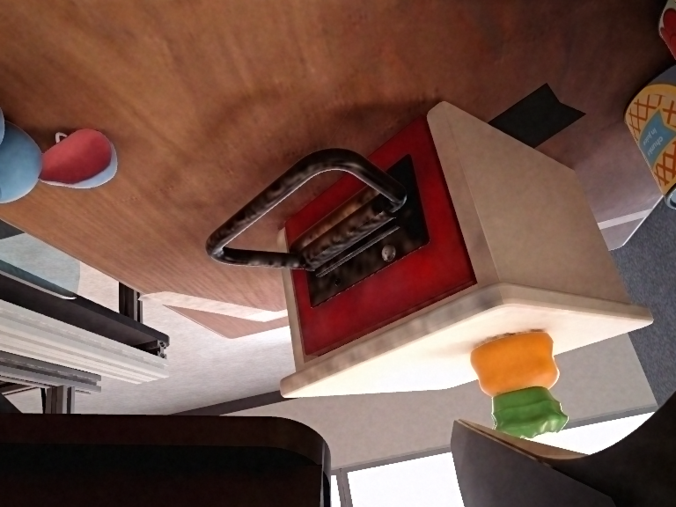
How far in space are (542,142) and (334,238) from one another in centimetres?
12.8

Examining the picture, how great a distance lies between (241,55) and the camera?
0.187 m

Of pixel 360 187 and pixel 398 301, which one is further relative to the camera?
pixel 360 187

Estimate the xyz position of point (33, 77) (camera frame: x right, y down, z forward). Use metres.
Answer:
(-0.107, -0.062, 0.179)

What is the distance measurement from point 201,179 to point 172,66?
74mm

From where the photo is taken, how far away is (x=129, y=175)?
0.240 metres

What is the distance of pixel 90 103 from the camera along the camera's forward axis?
0.195 metres

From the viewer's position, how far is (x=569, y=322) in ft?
0.758

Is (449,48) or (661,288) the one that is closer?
(449,48)

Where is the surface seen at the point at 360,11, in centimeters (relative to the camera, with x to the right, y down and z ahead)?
(0.8, -8.4, 17.8)

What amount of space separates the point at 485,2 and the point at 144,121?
139 mm

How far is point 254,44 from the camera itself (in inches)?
7.21

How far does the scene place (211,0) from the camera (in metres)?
0.164

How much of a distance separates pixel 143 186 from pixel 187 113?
0.057 meters

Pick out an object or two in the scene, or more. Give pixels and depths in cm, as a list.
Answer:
- blue toy (95, 167): 21.2 cm
- cream box (493, 179): 22.7 cm

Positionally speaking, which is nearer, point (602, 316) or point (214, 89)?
point (214, 89)

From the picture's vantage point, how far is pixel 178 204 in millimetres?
270

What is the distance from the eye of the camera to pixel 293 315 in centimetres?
28.8
